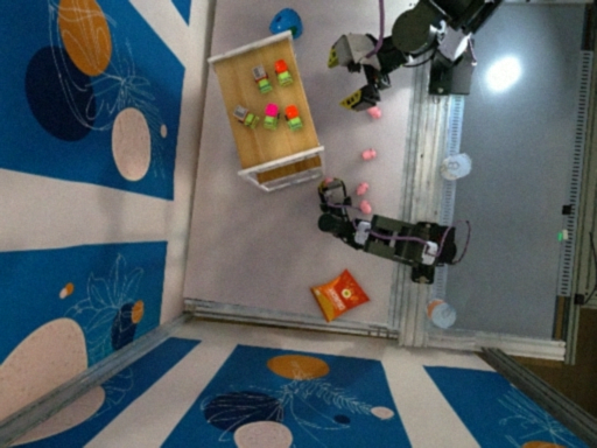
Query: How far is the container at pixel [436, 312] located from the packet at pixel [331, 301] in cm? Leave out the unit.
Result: 32.7
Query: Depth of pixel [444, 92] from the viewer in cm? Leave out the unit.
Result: 108.2
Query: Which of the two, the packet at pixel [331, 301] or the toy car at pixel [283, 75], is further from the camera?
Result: packet
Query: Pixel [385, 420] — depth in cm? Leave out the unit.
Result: 66.7
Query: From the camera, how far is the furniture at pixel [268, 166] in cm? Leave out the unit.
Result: 78.1
